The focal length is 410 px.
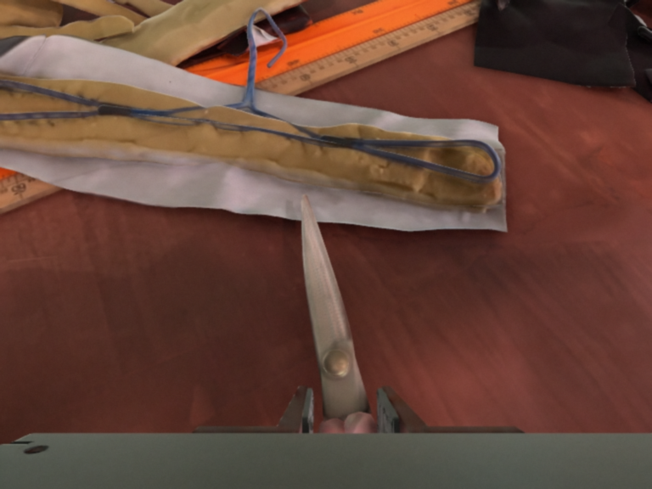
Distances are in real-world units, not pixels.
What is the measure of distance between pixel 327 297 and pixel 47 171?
25.4 centimetres

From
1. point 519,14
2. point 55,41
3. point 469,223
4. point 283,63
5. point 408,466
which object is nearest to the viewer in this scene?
point 408,466

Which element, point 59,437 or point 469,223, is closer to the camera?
point 59,437

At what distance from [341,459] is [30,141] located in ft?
1.143

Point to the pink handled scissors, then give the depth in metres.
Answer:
(325, 325), 0.199 metres

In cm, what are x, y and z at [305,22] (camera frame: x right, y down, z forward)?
(-2.1, -22.4, 41.5)

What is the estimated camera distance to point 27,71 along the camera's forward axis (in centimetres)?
33.2

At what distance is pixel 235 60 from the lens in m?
0.395

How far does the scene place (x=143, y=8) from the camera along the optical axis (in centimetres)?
41.9

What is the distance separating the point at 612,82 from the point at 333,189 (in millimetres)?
285

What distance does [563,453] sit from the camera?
82 millimetres

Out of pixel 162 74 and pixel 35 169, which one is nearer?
pixel 35 169

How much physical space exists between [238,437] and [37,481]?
3.7 cm

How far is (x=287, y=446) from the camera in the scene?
87mm

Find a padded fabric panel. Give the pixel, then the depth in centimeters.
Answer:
(429, 166), 29.6 centimeters

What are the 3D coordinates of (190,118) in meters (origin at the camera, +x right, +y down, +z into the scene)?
(-0.105, -0.097, 0.317)

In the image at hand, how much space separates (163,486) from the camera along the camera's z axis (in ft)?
0.225

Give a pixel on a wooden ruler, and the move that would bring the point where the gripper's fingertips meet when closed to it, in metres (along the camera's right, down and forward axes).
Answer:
(427, 29), offset (0.096, -0.296, 0.242)

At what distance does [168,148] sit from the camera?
1.014 feet

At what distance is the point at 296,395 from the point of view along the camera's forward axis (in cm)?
16.5
